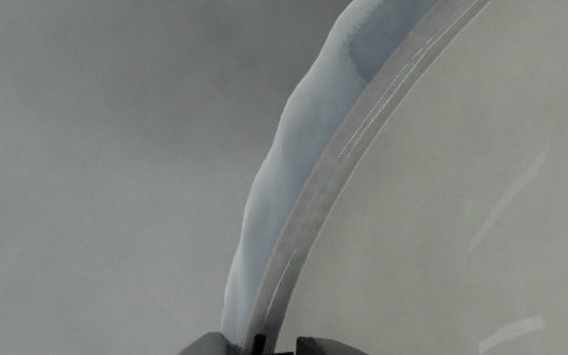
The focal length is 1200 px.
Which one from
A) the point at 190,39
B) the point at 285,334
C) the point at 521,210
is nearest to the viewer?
the point at 285,334

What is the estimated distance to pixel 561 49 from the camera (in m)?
0.14

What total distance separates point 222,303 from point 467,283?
0.11 metres

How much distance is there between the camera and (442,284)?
0.15 m

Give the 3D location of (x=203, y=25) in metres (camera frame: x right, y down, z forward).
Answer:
(-0.016, -0.030, 0.234)

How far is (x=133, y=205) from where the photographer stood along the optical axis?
247 millimetres

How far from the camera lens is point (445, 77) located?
0.444 feet

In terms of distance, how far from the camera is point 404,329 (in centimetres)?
14.7

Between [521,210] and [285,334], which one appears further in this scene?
[521,210]

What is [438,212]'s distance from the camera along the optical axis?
0.478ft

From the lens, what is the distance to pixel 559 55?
14.2 cm

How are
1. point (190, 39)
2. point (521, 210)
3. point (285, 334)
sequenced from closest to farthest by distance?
1. point (285, 334)
2. point (521, 210)
3. point (190, 39)

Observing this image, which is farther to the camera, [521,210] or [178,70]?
[178,70]

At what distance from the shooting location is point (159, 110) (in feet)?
0.79

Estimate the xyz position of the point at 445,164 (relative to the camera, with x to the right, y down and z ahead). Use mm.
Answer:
(19, -2, 143)

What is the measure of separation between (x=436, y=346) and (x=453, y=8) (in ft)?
0.25

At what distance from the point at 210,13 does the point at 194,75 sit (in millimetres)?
13

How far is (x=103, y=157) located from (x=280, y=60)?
4.1 centimetres

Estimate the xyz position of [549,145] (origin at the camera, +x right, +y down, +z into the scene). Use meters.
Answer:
(0.032, -0.004, 0.148)

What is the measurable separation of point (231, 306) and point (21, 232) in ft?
0.51

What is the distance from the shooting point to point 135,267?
25.3 cm
